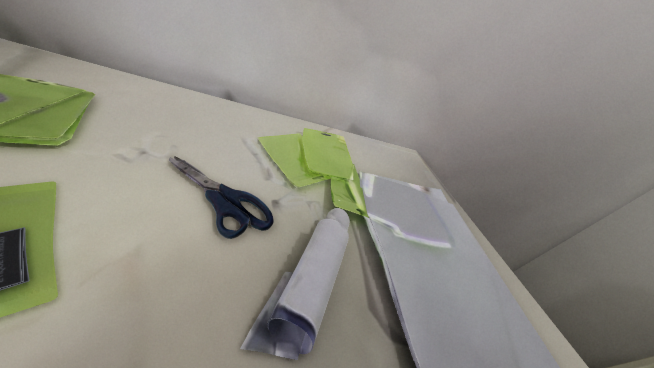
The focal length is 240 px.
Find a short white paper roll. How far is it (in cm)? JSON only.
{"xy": [315, 279], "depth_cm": 24.9}
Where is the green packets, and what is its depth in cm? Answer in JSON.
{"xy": [42, 119], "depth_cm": 33.0}
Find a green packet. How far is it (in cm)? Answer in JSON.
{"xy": [11, 97], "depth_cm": 33.6}
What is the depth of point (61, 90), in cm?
38.5
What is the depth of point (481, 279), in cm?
39.4
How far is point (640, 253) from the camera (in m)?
1.06
